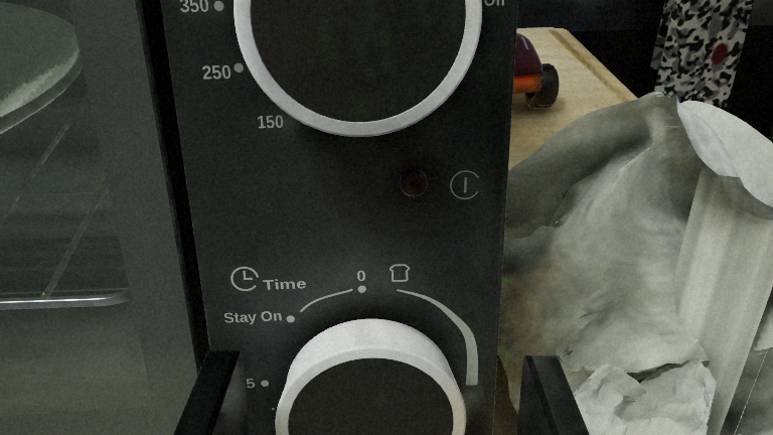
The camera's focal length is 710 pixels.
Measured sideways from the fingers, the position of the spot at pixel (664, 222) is 7.9 cm right.
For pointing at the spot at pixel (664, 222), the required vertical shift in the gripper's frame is up.
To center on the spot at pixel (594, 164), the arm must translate right.
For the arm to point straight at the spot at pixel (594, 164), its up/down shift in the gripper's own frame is 2.9 cm up.
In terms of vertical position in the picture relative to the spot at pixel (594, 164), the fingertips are further down.
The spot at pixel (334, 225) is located 3.6 cm from the end effector's fingertips.
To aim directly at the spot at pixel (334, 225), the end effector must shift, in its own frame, up.
